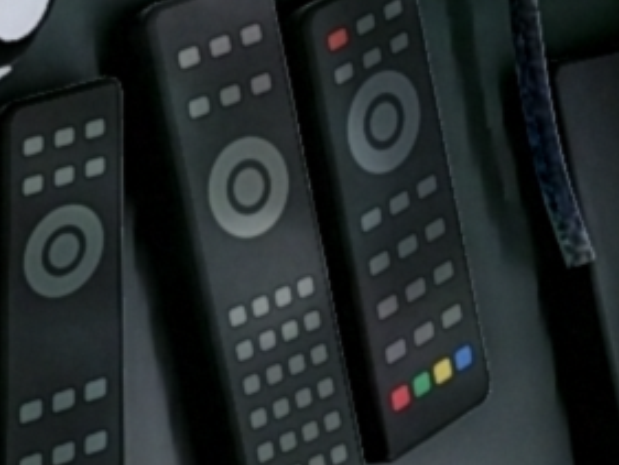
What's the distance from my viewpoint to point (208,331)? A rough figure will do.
56cm
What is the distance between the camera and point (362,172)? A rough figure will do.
60cm
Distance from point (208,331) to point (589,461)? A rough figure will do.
17cm
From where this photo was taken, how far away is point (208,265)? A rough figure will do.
56cm
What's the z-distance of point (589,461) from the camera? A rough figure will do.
66cm
